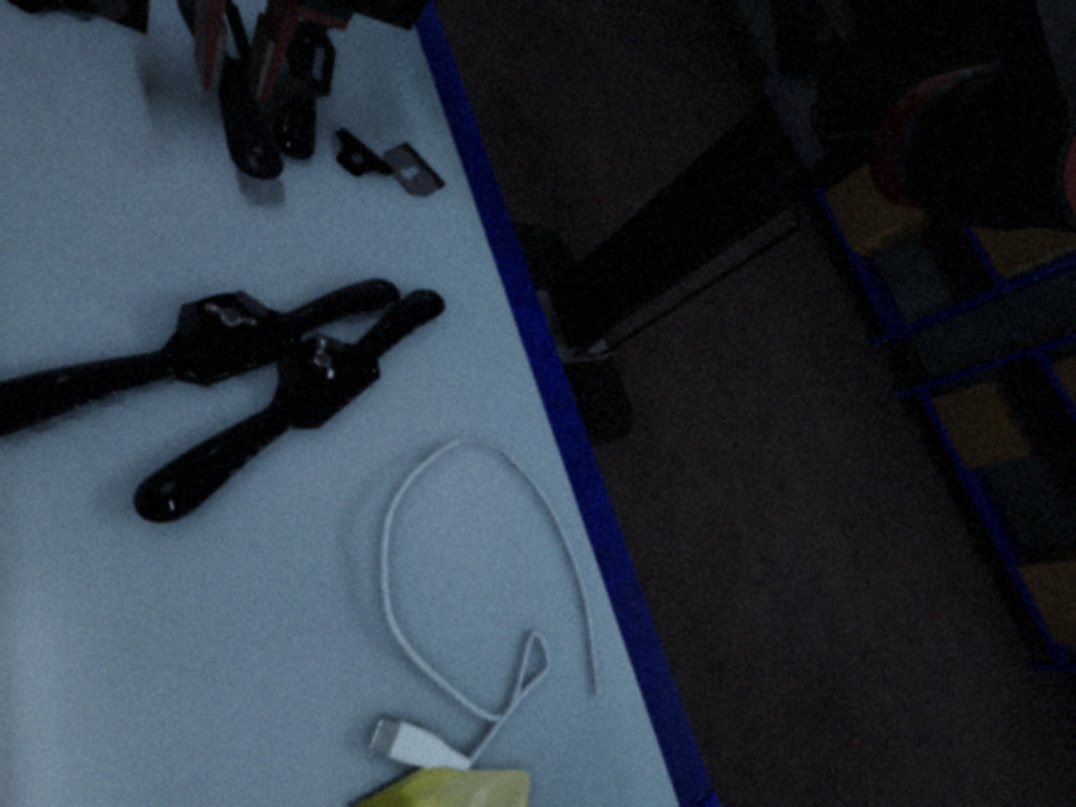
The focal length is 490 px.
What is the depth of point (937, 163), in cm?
20.7
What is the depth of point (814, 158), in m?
0.614
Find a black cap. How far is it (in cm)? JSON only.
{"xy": [358, 170], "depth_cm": 35.0}
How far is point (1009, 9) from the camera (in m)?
0.150
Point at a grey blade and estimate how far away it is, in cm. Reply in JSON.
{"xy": [427, 177], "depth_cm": 39.1}
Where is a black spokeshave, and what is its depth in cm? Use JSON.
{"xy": [227, 338], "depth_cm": 24.8}
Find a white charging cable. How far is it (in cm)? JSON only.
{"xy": [402, 740], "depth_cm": 23.3}
